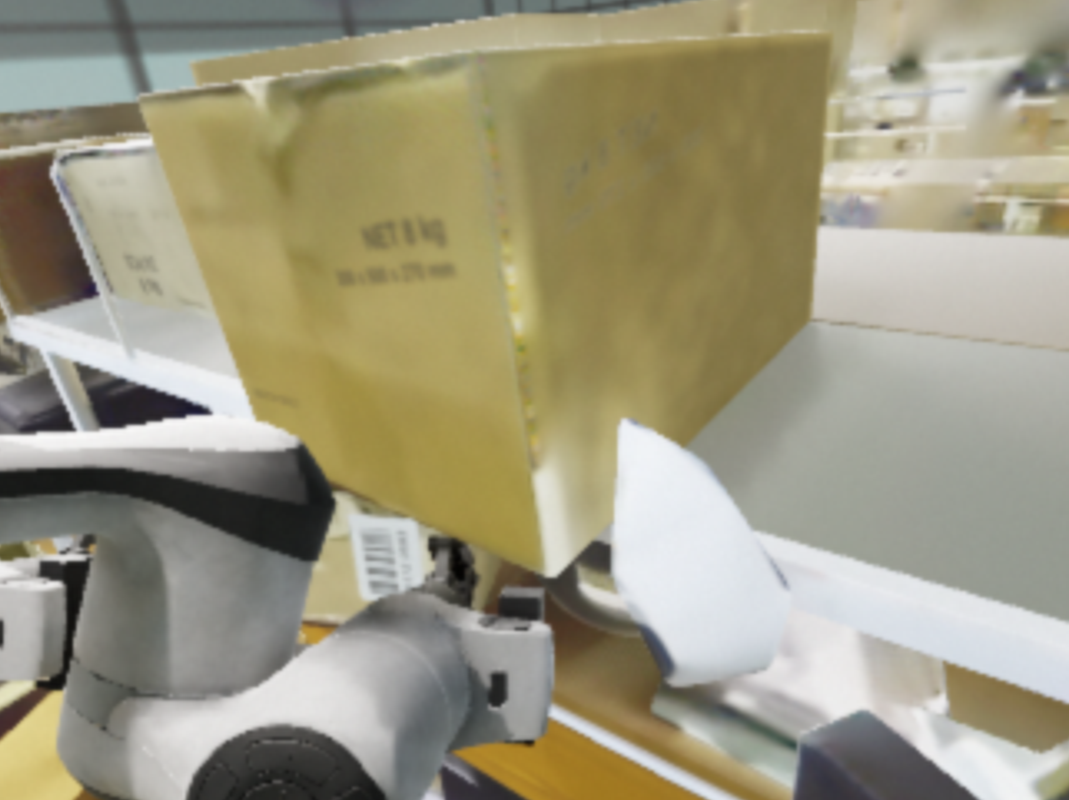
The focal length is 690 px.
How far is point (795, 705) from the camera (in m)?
0.536
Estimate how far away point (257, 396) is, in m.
0.529
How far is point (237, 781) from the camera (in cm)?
25.0
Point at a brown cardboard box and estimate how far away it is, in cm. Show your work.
Location: (536, 273)
Endpoints: (483, 50), (512, 564)
Size in the image = √((512 − 483)² + (564 − 50)²) = 515 px
True size ≈ 27.0 cm
Depth = focal length × true size ÷ size in the image = 690 × 27.0 ÷ 515 = 36.2 cm
